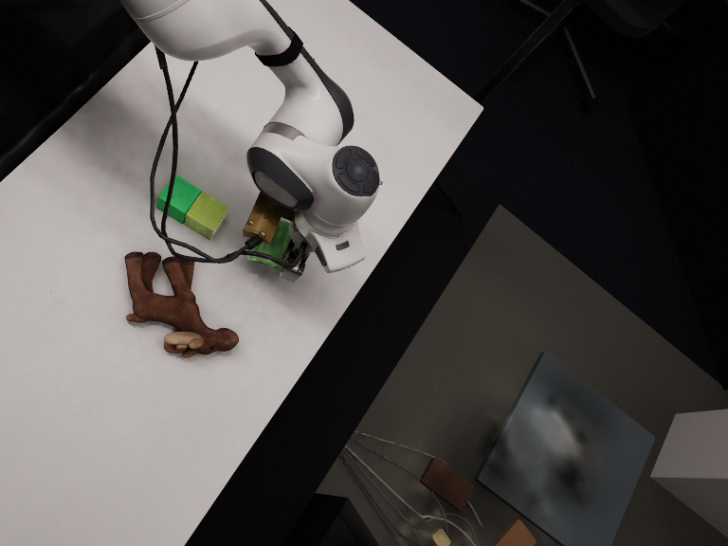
Does the spot at (x=526, y=375) lie beyond 3 meters of the camera?
No.
Does the brown toy at pixel (x=186, y=311) lie beyond 2.7 meters of the camera?
No.
Does the yellow green cube at pixel (x=204, y=208) lie beyond 0.6 meters of the camera?
Yes.
Does the spot at (x=510, y=525) lie beyond 1 meter of the camera?
Yes.
Does the spot at (x=266, y=362) lie beyond 2 meters of the camera?
No.
Does the spot at (x=436, y=427) lie beyond 4.8 meters of the camera?
No.
Is the spot at (x=406, y=327) further back in the scene than the spot at (x=674, y=260)?
No.
The spot at (x=416, y=159) is less than 0.7 meters from camera, true?
No.
